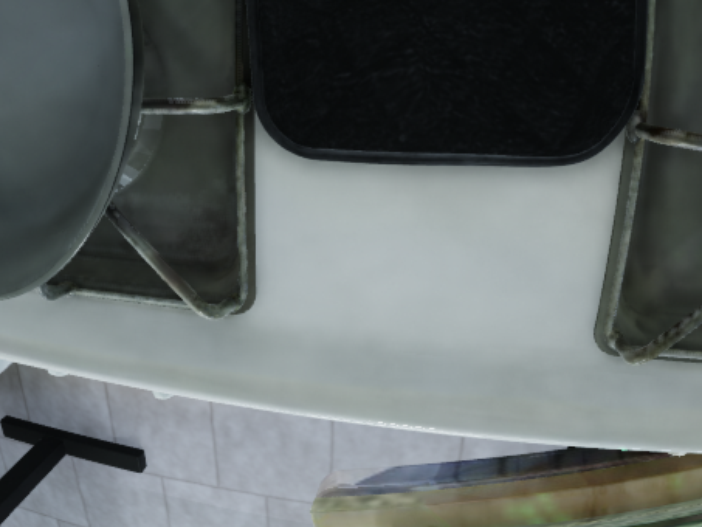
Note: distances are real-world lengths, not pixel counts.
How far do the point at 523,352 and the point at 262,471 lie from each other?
133.5cm

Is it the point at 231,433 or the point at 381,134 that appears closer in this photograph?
the point at 381,134

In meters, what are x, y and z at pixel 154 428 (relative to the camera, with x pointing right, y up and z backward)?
(-0.515, -0.435, -1.517)

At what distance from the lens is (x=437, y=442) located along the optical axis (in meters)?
1.37

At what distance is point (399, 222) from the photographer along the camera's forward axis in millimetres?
283

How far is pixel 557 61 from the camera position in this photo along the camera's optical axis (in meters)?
0.24

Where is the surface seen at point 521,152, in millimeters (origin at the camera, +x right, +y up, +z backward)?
(74, 48, -256)

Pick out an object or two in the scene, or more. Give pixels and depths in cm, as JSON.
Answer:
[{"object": "black oven mat", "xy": [400, 30], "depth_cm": 24.8}]

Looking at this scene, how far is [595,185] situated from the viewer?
0.855 feet

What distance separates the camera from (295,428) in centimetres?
143.0

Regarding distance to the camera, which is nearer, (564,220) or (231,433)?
(564,220)

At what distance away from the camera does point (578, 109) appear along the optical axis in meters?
0.24

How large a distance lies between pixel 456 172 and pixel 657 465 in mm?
324

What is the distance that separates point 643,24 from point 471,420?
0.20 m

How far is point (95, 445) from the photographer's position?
1.54 meters

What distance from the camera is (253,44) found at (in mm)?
259

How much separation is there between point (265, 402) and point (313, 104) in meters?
0.15
